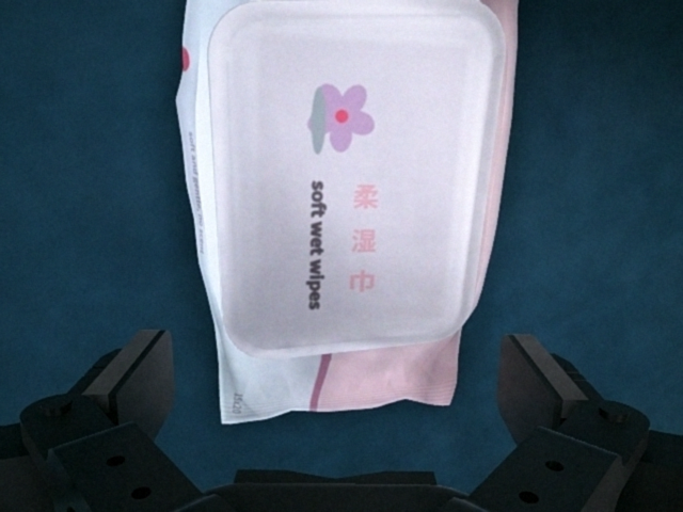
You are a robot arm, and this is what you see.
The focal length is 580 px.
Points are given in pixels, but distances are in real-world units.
How far do you reckon the spot at pixel (670,506) is from the spot at pixel (506,137)? Roughly is fine.
Answer: 12 cm
How far is the spot at pixel (463,51) away from the spot at pixel (358,191)? Roughly is fine.
Answer: 4 cm
closer one? the spot at pixel (463,51) / the spot at pixel (193,342)
Answer: the spot at pixel (463,51)
Camera-to-spot at pixel (358,191) range? Roughly is fine.
Answer: 15 cm
Tell me the distance from the viewpoint to the spot at pixel (167,37). Roughly is fine.
Answer: 18 cm
